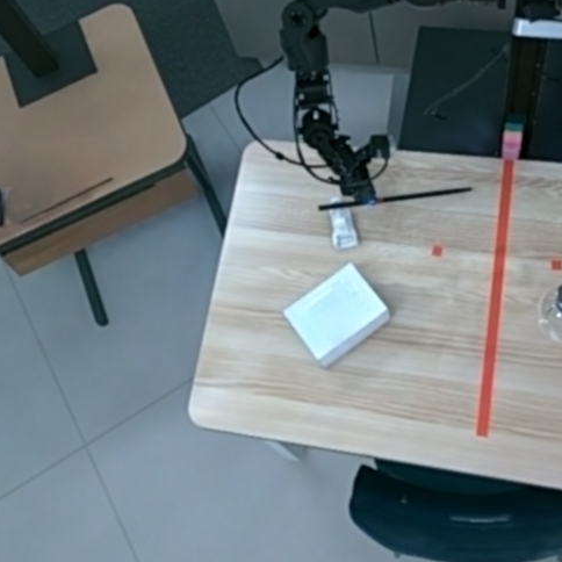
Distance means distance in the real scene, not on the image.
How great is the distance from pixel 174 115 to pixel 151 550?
114.9 cm

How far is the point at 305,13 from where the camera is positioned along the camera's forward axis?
1.409 m

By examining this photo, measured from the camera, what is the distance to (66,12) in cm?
295.7

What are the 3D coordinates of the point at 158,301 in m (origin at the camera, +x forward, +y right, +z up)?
(2.550, -0.356, -0.056)

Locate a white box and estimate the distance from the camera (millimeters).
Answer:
(328, 322), 1601 millimeters

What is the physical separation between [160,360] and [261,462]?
1.335 feet

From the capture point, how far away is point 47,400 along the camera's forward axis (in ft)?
8.258

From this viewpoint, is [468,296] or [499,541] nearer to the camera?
[499,541]

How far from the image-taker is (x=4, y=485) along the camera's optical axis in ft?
8.072

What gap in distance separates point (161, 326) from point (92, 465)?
1.370 feet

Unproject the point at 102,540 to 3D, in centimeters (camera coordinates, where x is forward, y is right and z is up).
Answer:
(236.2, -46.9, -67.6)

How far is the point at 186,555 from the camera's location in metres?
2.310

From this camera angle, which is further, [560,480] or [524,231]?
[524,231]

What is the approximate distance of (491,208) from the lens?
1.692 m

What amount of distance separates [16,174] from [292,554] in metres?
1.153

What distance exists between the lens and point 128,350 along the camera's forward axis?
2519 millimetres

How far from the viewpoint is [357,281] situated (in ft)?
5.296
